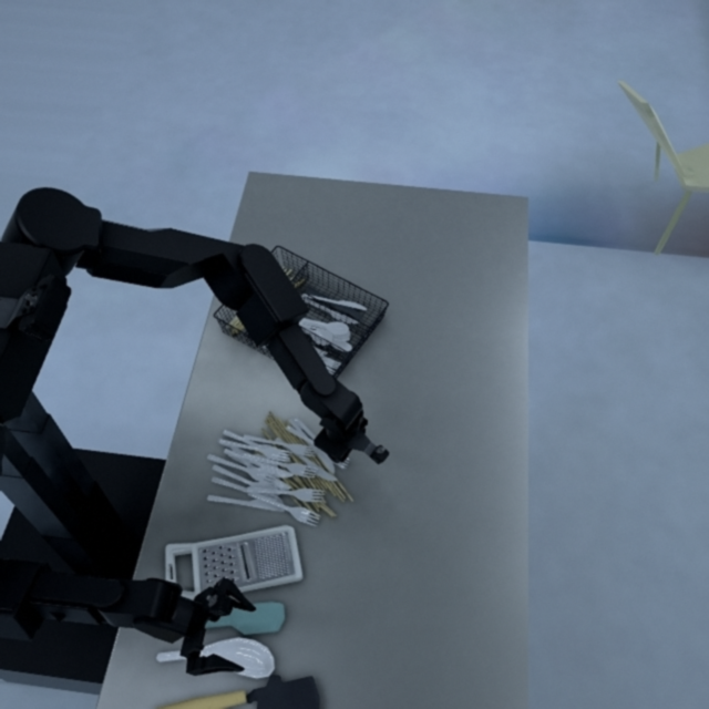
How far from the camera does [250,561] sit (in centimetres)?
145.3

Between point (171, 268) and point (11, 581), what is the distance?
57.3 centimetres

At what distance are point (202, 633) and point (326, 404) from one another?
438 millimetres

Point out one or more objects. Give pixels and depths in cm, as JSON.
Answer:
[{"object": "white fork", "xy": [297, 512], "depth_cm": 151.9}]

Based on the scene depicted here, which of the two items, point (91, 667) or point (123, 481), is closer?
point (91, 667)

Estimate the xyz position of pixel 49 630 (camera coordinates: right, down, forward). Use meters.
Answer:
(-0.771, 0.698, 1.907)

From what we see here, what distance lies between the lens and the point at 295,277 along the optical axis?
1789 mm

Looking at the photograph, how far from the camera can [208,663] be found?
119.3 cm

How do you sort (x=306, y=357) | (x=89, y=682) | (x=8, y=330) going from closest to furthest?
(x=8, y=330) → (x=306, y=357) → (x=89, y=682)

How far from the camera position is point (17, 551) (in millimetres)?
2019

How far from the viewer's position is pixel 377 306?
1790 mm

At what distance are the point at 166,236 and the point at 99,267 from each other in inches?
5.27

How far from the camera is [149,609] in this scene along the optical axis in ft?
3.869

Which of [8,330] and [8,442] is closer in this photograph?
[8,330]

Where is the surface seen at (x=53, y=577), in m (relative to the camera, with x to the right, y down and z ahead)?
(-0.485, 0.360, 1.217)

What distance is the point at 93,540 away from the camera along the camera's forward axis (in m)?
1.784

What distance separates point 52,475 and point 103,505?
0.219 metres

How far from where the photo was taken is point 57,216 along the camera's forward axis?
119.6 cm
